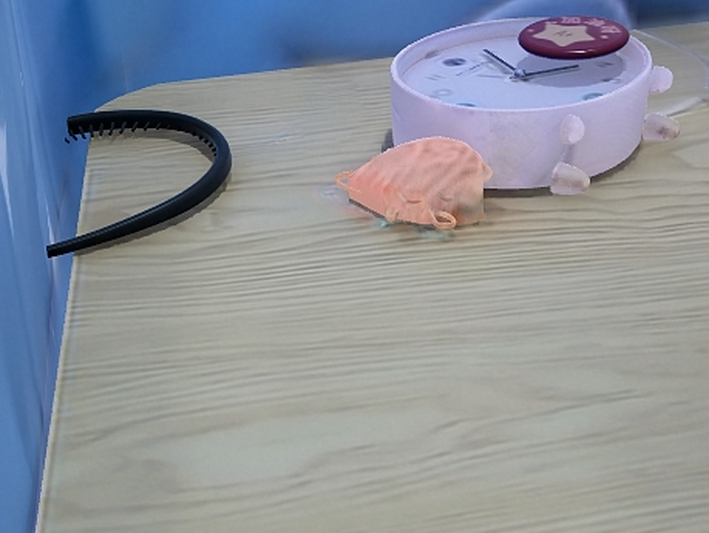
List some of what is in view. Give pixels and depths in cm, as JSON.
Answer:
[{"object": "dark magenta brooch", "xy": [569, 33], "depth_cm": 67.2}, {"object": "peach hair tie", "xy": [439, 187], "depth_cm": 60.7}, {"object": "black plastic headband", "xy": [113, 230], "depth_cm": 62.0}]

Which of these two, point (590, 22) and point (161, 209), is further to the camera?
point (590, 22)

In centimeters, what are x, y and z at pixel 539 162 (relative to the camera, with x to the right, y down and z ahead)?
(8.1, -4.5, 62.9)

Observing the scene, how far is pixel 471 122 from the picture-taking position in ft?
2.050

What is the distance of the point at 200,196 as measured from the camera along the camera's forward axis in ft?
2.111

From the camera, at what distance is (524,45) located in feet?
2.187

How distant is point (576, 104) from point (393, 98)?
0.092 meters

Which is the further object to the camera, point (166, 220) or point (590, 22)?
point (590, 22)

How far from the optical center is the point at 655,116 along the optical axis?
2.179ft

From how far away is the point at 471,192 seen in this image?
609 mm

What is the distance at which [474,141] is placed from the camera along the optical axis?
2.064ft

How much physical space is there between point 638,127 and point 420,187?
0.115 meters

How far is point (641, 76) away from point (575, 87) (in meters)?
0.033

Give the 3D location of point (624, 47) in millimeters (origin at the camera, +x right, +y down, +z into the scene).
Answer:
(130, -105, 687)

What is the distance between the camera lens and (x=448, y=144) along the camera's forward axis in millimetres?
612

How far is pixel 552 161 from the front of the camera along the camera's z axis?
630 millimetres

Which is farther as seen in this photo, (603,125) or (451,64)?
(451,64)

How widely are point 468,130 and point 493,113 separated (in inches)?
0.58
